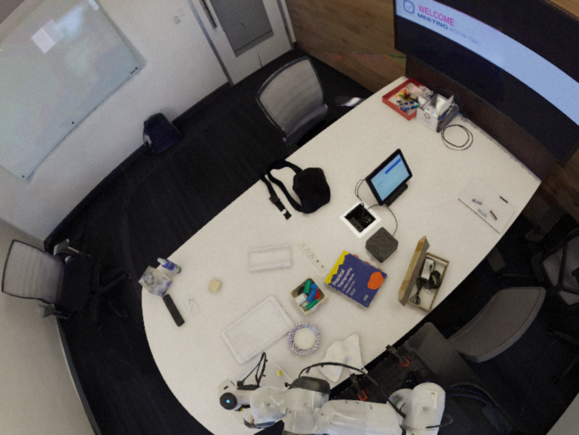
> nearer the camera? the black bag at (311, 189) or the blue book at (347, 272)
the blue book
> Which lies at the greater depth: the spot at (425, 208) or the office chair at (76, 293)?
the office chair at (76, 293)
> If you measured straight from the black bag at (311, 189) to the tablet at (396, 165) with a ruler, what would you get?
0.46 m
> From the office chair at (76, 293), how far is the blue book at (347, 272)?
2.16 m
